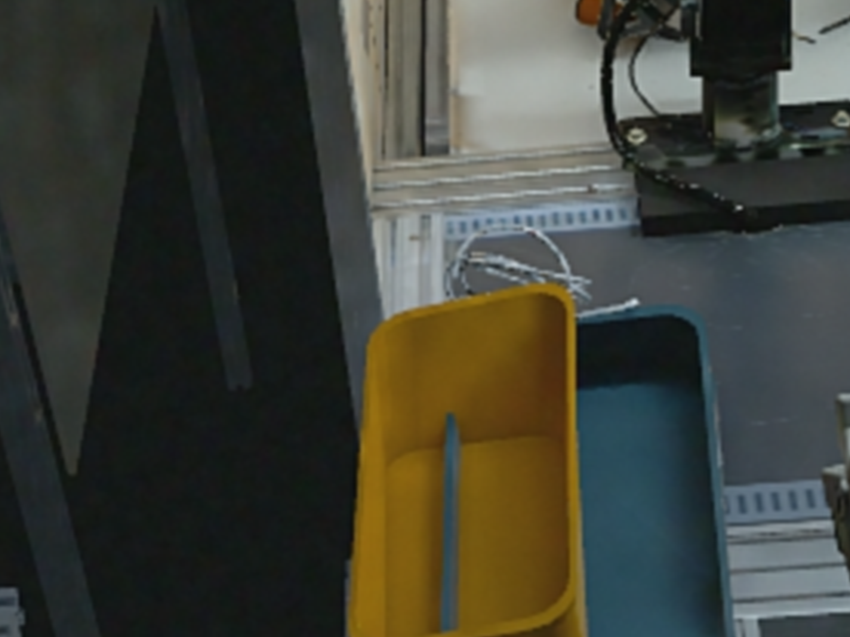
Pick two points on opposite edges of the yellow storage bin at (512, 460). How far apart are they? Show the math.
Real size ≈ 15.3 cm
Edges: (357, 509), (578, 500)
Size in pixels = √((578 - 357)² + (509 - 500)²) = 221 px
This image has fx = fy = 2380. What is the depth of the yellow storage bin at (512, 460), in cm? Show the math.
Distance = focal length · real size / size in pixels = 2380 · 15.3 / 221 = 164.8 cm
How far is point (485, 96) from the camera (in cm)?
213.1
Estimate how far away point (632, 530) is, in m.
1.66
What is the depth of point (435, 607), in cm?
158.3
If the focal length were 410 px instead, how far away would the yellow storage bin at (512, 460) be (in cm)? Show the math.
Distance = focal length · real size / size in pixels = 410 · 15.3 / 221 = 28.4 cm
